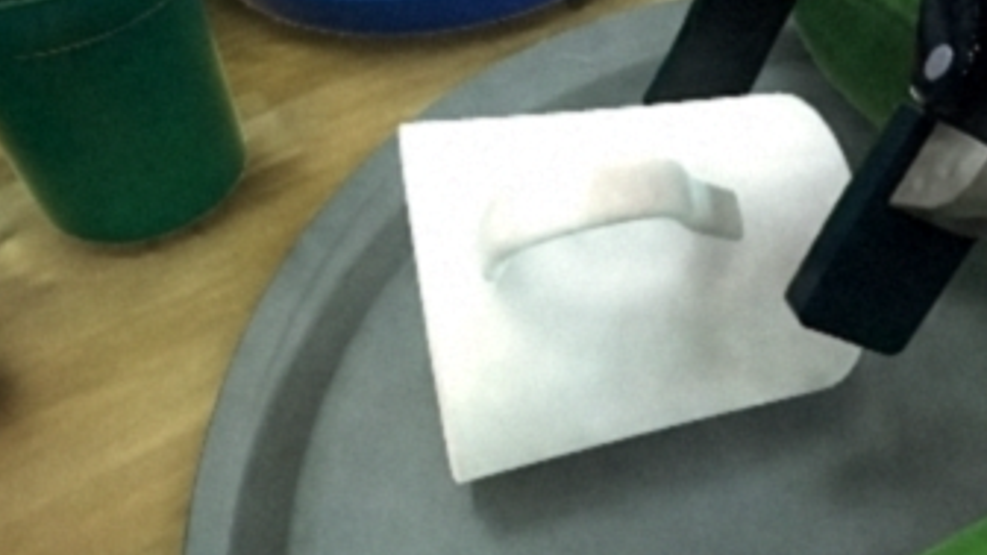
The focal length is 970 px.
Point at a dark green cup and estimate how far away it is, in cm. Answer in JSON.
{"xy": [48, 4], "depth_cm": 21.0}
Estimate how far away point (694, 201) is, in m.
0.152
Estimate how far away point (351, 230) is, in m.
0.255
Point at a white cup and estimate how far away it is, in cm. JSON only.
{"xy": [580, 221], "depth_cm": 14.0}
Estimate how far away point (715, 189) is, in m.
0.168
